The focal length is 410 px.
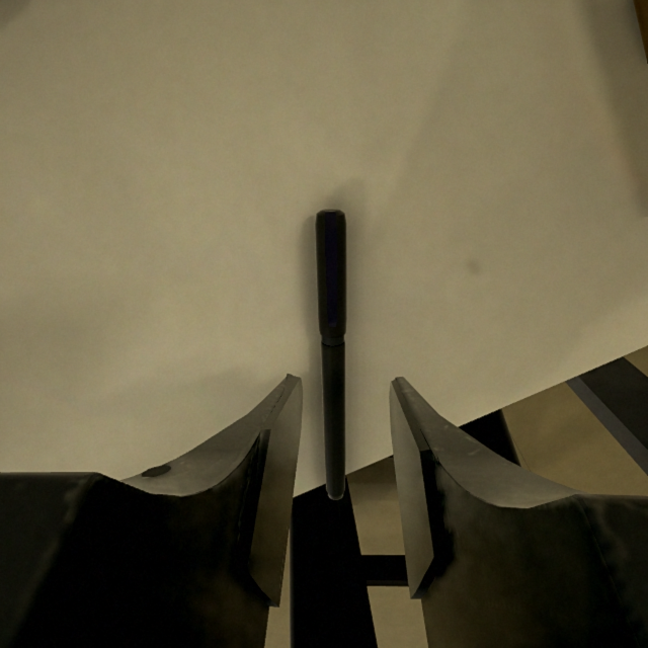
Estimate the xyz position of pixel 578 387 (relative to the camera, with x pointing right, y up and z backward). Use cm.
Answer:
(24.5, -6.1, -39.5)

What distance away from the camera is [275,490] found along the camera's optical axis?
0.333 ft

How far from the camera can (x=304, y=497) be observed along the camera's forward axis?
1.651ft

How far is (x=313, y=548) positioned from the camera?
45.0 cm

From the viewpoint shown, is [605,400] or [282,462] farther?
[605,400]

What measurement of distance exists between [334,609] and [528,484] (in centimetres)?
42.1

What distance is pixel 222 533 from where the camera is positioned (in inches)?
2.69

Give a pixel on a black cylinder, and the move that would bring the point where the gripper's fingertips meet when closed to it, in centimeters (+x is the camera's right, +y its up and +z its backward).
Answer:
(333,294), offset (-0.3, 2.8, -1.1)

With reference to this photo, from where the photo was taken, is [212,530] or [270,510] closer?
[212,530]

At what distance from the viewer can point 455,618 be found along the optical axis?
74 mm

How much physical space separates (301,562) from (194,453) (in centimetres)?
42.7

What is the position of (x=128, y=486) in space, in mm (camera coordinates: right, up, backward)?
(-19, -16, -39)

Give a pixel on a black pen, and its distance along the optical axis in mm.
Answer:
[336,479], 203 mm

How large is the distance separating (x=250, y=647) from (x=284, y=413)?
0.051 meters

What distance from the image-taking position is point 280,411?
10.4cm

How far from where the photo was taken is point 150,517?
0.144 feet

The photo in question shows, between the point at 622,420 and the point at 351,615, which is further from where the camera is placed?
the point at 351,615

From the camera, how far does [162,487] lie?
0.062 meters

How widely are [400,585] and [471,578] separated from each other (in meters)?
0.784
